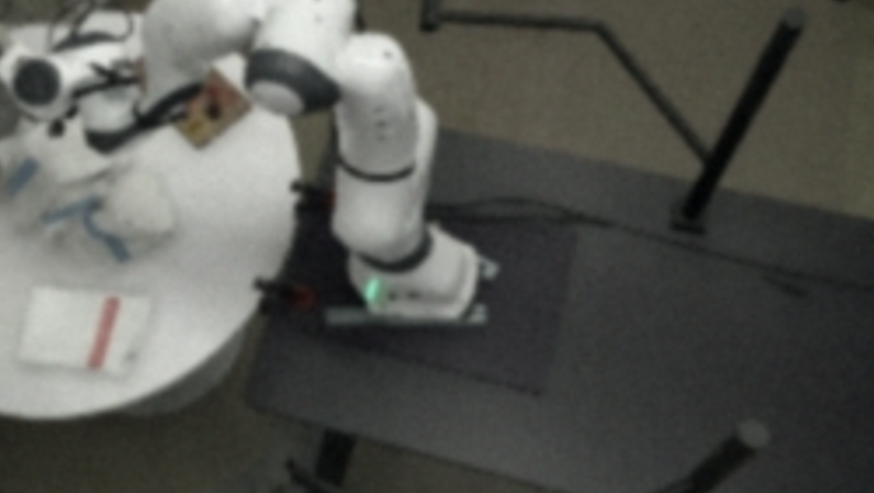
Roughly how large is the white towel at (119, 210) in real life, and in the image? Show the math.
True size ≈ 20.5 cm
Edge pixels: (66, 237), (160, 190)
Apparent size = √((160 − 66)² + (237 − 190)²) = 105 px
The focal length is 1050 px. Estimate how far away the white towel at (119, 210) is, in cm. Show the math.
Depth = focal length × true size ÷ apparent size = 1050 × 20.5 ÷ 105 = 205.0 cm
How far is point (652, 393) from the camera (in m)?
1.76
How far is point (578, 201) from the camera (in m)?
1.94
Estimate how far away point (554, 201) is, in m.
1.94
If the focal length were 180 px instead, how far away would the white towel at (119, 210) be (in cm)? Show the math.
Depth = focal length × true size ÷ apparent size = 180 × 20.5 ÷ 105 = 35.1 cm
